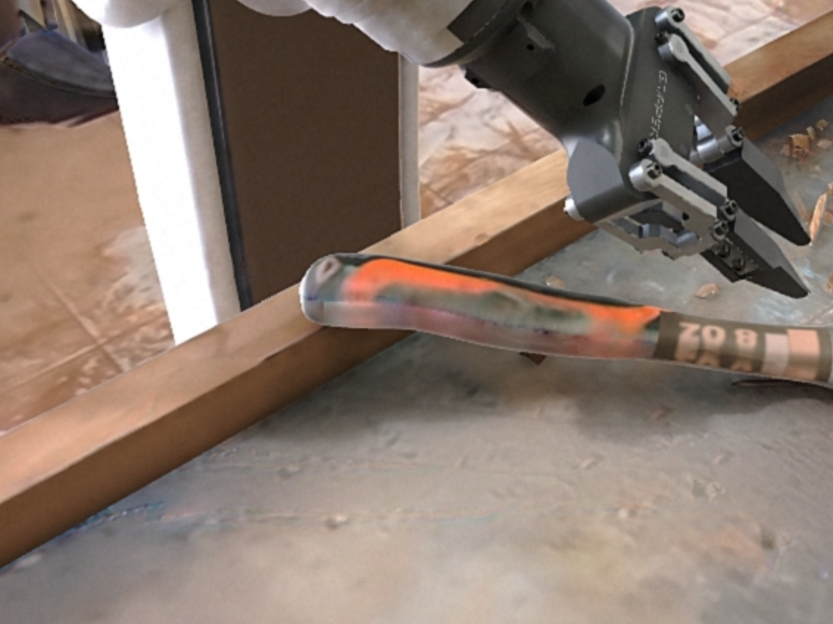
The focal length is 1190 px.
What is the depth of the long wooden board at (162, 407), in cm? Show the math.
Actual size ≈ 4.9 cm
Endpoints: (138, 364), (191, 459)
Size in pixels = √((191 − 138)² + (459 − 364)²) = 109 px
Depth = focal length × actual size / size in pixels = 1190 × 4.9 / 109 = 53.5 cm
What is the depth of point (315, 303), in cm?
53.8
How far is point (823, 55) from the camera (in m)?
0.737
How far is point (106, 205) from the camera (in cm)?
208.8
